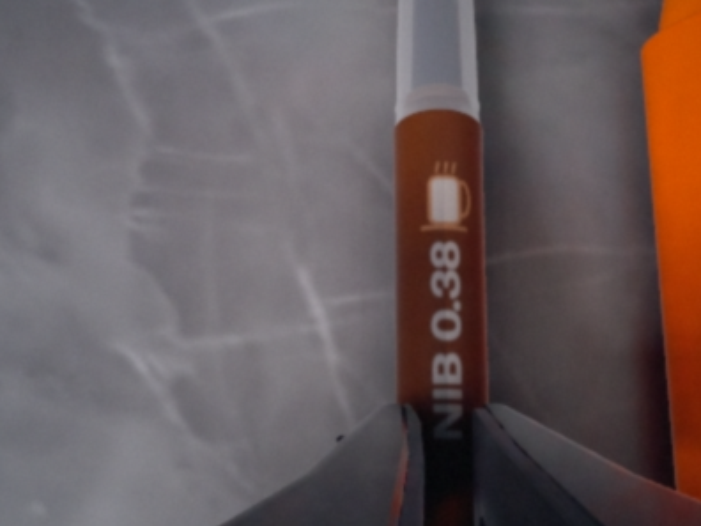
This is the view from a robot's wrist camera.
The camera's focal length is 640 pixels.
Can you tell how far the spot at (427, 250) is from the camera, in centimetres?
Around 7.6 cm.

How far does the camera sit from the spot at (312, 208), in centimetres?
Around 10.2 cm.

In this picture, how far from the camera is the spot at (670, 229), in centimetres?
Around 8.8 cm.

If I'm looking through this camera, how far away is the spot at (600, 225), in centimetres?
Around 9.8 cm.

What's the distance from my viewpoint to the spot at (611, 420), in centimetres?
Around 9.1 cm.

